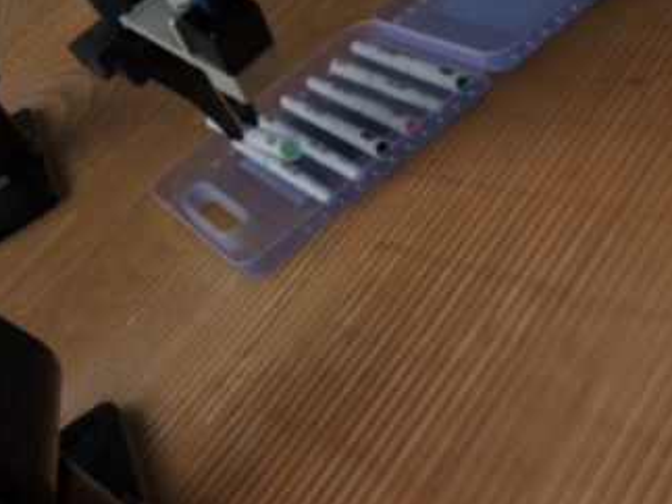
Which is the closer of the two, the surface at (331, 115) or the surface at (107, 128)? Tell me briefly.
The nearer one is the surface at (331, 115).
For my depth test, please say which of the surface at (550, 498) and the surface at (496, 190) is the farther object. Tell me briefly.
The surface at (496, 190) is the farther one.
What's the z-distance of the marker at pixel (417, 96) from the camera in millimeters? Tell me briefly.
Close to 553mm.
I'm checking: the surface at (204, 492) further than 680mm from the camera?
Nope
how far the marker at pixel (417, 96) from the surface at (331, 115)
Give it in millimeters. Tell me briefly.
It comes to 63mm.
